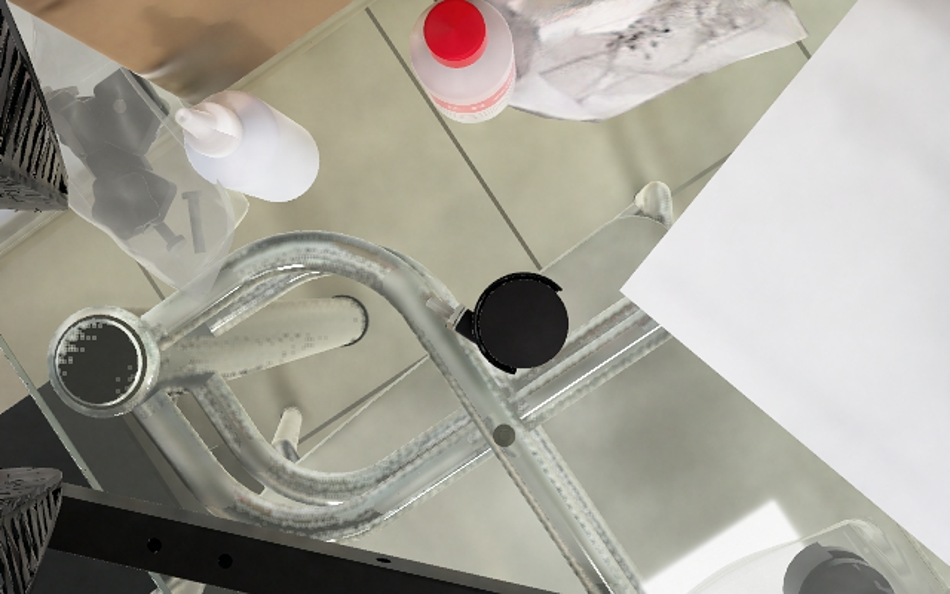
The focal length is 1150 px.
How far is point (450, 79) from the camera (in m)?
0.448
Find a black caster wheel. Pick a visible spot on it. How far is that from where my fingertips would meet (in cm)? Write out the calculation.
Where the fingertips would meet: at (44, 338), depth ~ 19.6 cm
Black caster wheel: at (530, 317), depth ~ 49.3 cm
Ahead = object depth - fingertip depth = 49.3 - 19.6 = 29.7 cm
Right of the fingertips ~ 9.8 cm
Down from the fingertips ~ 0.1 cm
Straight-line distance = sqrt(ahead**2 + right**2 + down**2) = sqrt(29.7**2 + 9.8**2 + 0.1**2) = 31.3 cm
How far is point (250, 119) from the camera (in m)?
0.439
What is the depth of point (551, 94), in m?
0.517
